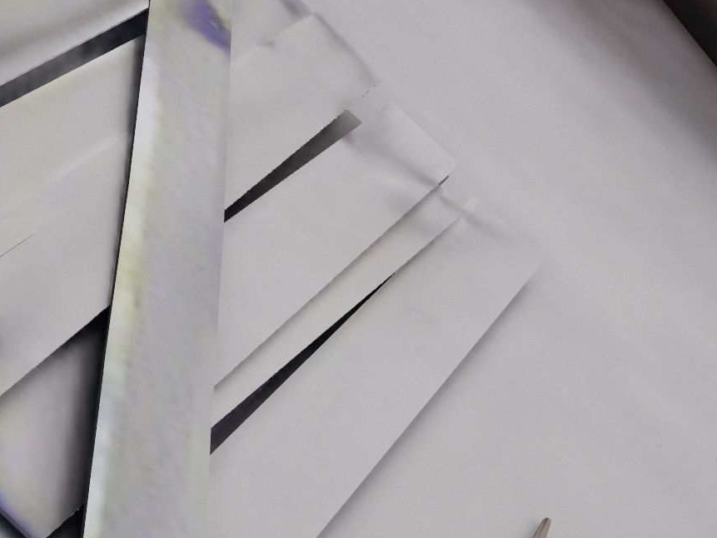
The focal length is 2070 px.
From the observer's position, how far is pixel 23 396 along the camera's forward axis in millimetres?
428

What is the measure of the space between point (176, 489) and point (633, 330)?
0.304 m

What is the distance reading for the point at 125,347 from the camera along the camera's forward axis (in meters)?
0.449

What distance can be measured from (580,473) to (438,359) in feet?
0.201

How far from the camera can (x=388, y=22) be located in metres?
0.750

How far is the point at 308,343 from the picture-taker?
0.528m

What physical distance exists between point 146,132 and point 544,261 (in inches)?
8.09

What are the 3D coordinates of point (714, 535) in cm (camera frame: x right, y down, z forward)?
(10.9, 8.2, 63.0)

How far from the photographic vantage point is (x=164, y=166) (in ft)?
1.697

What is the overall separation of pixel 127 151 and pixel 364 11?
244 millimetres

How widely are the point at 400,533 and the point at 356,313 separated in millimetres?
72

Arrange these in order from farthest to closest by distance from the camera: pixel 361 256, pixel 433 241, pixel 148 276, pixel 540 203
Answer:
pixel 540 203, pixel 433 241, pixel 361 256, pixel 148 276

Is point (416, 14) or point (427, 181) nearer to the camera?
point (427, 181)

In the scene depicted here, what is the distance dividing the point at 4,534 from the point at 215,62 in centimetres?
21.5

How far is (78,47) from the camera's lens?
56.9 cm

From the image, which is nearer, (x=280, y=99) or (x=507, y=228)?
(x=280, y=99)

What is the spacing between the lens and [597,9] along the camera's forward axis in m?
0.908

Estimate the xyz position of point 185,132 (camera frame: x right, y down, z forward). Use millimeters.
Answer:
(-45, -36, 539)

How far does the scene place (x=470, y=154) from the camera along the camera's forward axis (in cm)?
71.4

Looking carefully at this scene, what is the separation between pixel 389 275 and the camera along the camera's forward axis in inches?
23.09

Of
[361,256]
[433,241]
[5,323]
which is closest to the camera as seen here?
[5,323]

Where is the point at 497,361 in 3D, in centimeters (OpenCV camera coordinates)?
(4.2, 2.8, 62.1)
